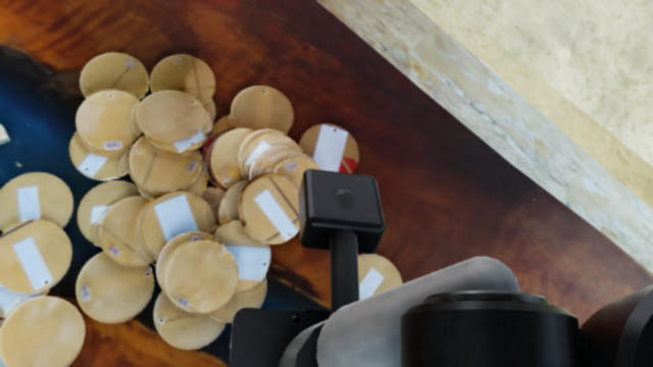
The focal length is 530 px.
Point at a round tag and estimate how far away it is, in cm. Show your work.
Position in the image: (93, 218)
Edges: (82, 234), (123, 181)
Span in pixels = sqrt((123 - 82)^2 + (234 - 181)^2) = 67 px
Physical span ≈ 4.6 cm
Distance from the camera = focal length * physical span / span in pixels = 530 * 4.6 / 67 = 36.4 cm
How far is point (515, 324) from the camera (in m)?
0.153
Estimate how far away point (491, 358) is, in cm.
15.1
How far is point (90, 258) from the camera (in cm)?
36.9
